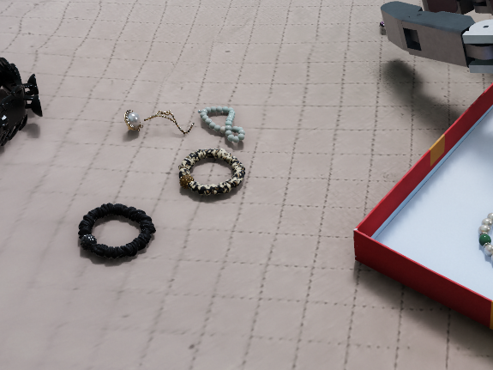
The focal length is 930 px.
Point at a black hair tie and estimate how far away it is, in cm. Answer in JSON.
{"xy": [107, 251], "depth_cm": 70.5}
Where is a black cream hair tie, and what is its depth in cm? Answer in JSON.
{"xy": [223, 188], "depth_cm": 76.7}
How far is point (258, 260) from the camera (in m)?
0.711
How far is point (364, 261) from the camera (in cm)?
70.4
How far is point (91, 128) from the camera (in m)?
0.845
